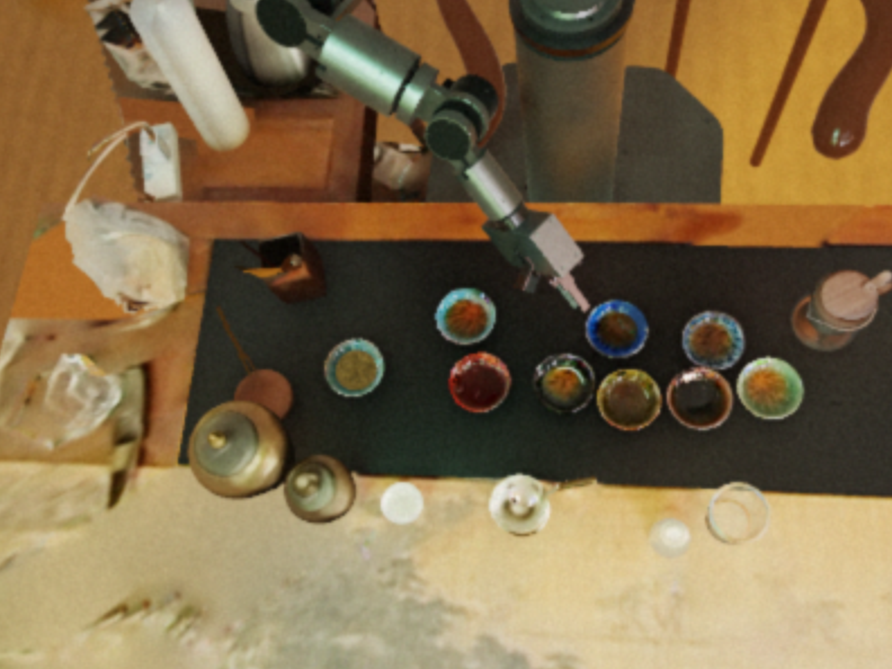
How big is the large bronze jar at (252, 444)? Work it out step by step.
Physical size ≈ 12.9 cm
Edge pixels: (190, 466), (287, 433)
Size in pixels = √((287 - 190)² + (466 - 433)²) = 102 px
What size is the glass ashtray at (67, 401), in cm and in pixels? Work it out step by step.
Physical size ≈ 9.8 cm
Edge pixels: (51, 420), (98, 369)
Size in pixels = √((98 - 51)² + (420 - 369)²) = 69 px
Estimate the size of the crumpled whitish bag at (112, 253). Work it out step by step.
Physical size ≈ 18.7 cm
Edge pixels: (65, 236), (186, 280)
Size in pixels = √((186 - 65)² + (280 - 236)²) = 129 px
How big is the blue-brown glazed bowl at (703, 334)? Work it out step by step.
Physical size ≈ 8.4 cm
Edge pixels: (682, 340), (745, 340)
Size in pixels = 745 - 682 = 63 px
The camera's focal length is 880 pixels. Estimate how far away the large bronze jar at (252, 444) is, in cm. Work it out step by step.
Depth = focal length · physical size / size in pixels = 880 · 12.9 / 102 = 111.3 cm
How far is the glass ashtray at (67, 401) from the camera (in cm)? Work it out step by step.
Depth = focal length · physical size / size in pixels = 880 · 9.8 / 69 = 125.0 cm
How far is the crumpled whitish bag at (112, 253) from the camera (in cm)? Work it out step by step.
Depth = focal length · physical size / size in pixels = 880 · 18.7 / 129 = 127.6 cm
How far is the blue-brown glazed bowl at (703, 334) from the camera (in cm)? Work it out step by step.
Depth = focal length · physical size / size in pixels = 880 · 8.4 / 63 = 117.3 cm
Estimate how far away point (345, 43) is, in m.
1.06
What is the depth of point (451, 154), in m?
1.10
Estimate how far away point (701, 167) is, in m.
1.71
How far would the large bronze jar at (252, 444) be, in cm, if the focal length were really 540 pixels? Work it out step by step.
Depth = focal length · physical size / size in pixels = 540 · 12.9 / 102 = 68.3 cm
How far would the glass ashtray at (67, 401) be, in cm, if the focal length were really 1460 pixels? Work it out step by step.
Depth = focal length · physical size / size in pixels = 1460 · 9.8 / 69 = 207.4 cm
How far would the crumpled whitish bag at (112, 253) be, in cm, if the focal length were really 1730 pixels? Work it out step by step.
Depth = focal length · physical size / size in pixels = 1730 · 18.7 / 129 = 250.8 cm
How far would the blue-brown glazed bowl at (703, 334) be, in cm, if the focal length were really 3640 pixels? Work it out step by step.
Depth = focal length · physical size / size in pixels = 3640 · 8.4 / 63 = 485.3 cm
